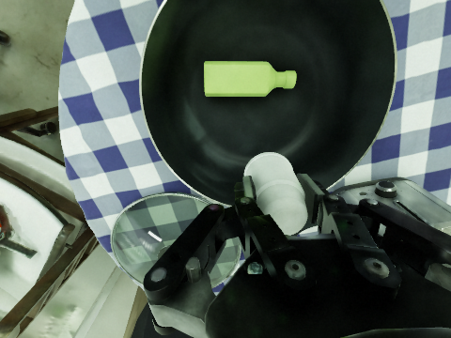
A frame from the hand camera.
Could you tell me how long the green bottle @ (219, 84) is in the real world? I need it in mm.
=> 117 millimetres
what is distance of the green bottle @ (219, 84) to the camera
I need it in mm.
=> 260 millimetres
